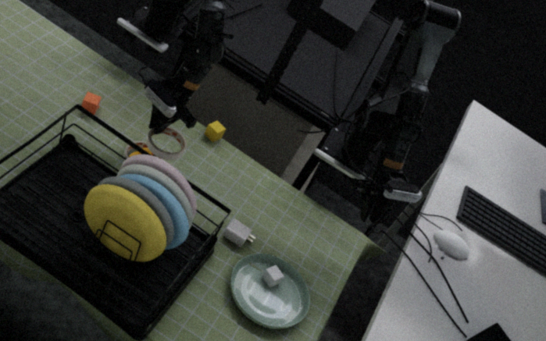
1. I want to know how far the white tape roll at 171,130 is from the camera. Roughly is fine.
1.6 meters
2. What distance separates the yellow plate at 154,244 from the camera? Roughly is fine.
1.3 meters
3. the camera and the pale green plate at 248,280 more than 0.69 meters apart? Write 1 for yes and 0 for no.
1
